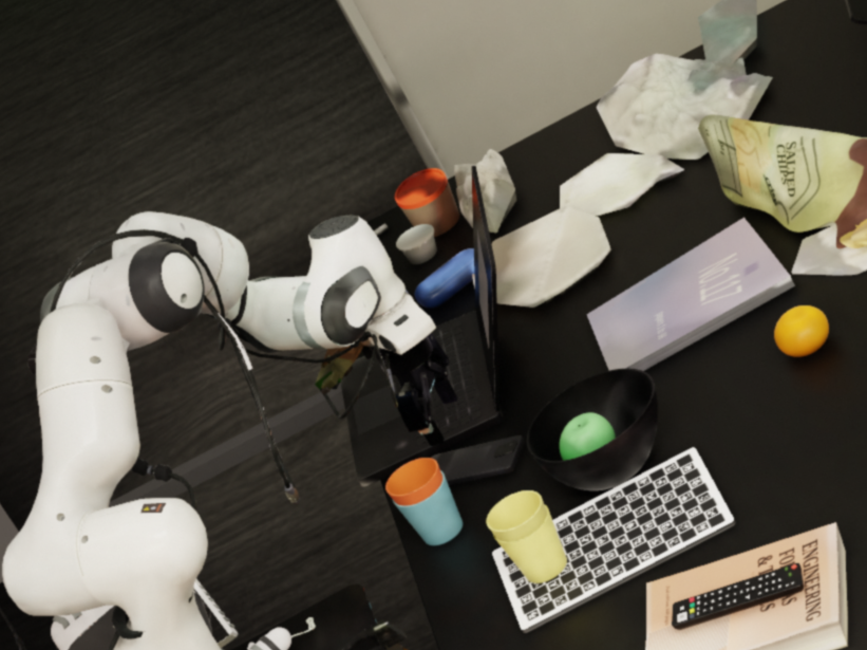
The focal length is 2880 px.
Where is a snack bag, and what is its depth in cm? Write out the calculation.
Pixel: (785, 168)
Edge pixels: (820, 228), (836, 132)
Size in pixels = √((836 − 820)² + (228 − 132)²) = 97 px
Actual size ≈ 14.0 cm
Distance = focal length × actual size ÷ size in pixels = 2880 × 14.0 ÷ 97 = 415.7 cm
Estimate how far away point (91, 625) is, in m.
3.536
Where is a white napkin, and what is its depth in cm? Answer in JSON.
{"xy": [618, 171], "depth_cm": 448.6}
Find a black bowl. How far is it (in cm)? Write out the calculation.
Pixel: (633, 426)
Edge pixels: (538, 463), (657, 404)
Size in pixels = √((657 − 538)² + (463 − 404)²) = 133 px
Actual size ≈ 17.4 cm
Distance = focal length × actual size ÷ size in pixels = 2880 × 17.4 ÷ 133 = 376.8 cm
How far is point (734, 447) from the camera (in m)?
3.740
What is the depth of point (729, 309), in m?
3.984
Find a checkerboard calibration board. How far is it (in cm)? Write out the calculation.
Pixel: (691, 508)
Edge pixels: (506, 593), (715, 485)
Size in pixels = √((715 − 506)² + (593 − 485)²) = 235 px
Actual size ≈ 30.1 cm
Distance = focal length × actual size ÷ size in pixels = 2880 × 30.1 ÷ 235 = 368.9 cm
